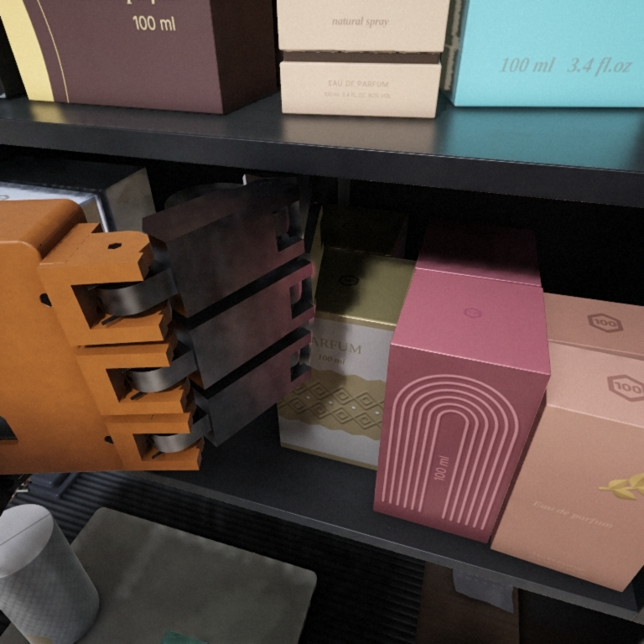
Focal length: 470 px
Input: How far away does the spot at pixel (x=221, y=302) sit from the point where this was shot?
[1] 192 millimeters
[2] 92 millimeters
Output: 1
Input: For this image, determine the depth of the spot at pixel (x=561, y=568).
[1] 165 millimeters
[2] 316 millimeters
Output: 2
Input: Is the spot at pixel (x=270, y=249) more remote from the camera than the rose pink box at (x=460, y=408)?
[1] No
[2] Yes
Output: 1
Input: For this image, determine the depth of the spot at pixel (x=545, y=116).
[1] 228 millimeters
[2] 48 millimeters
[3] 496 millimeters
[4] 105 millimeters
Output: 1
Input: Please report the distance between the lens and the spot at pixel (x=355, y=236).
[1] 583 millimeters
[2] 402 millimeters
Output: 2
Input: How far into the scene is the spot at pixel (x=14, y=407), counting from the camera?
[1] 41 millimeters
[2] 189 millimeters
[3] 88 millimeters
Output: 2
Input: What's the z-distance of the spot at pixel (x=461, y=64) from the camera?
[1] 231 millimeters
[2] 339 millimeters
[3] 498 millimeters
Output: 1
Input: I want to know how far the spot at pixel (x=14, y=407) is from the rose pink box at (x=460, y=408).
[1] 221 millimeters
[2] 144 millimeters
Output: 1
